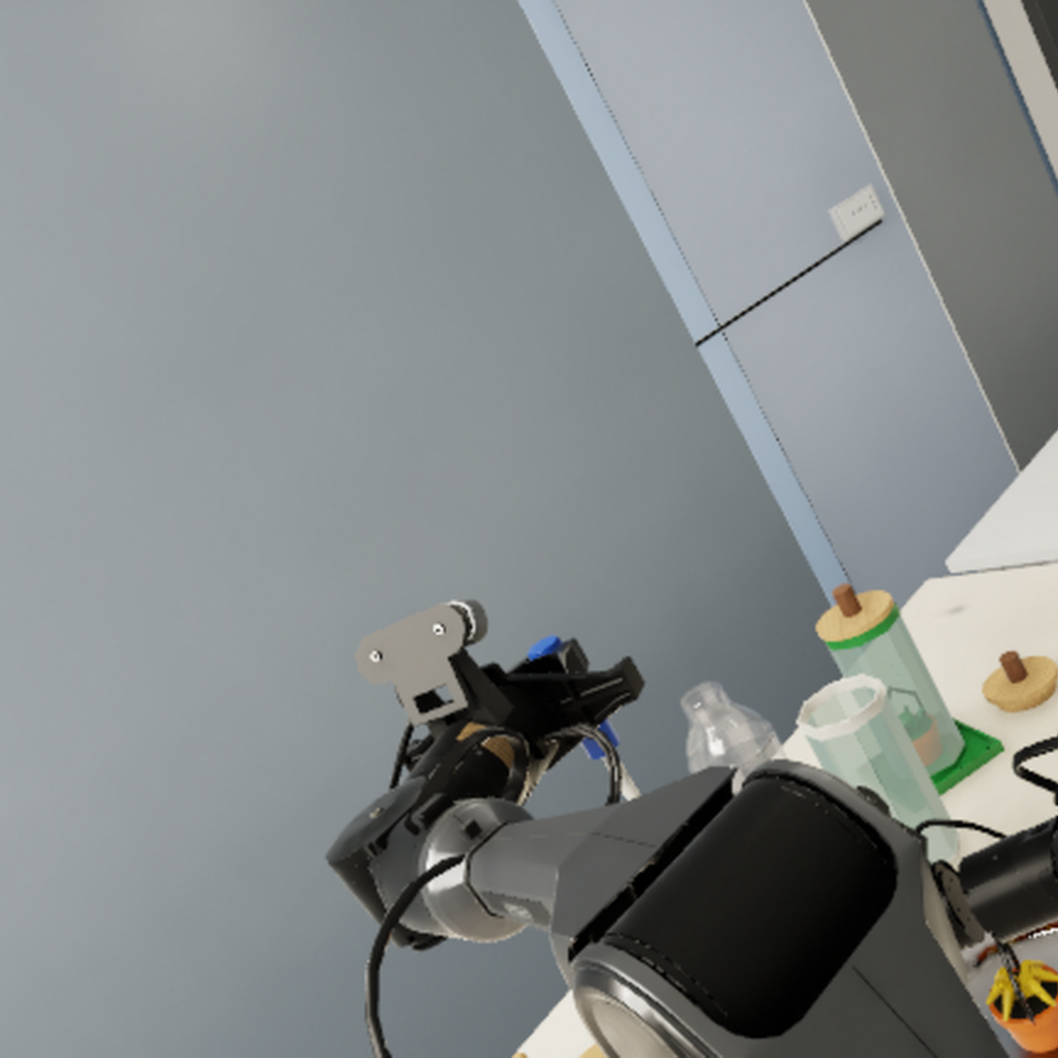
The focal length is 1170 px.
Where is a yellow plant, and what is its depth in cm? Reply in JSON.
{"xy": [1046, 1022], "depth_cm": 81.0}
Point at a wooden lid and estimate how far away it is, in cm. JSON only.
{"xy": [841, 620], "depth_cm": 117.7}
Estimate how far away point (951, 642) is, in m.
1.45
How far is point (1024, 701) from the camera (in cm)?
121.7
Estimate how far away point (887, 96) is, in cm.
213.3
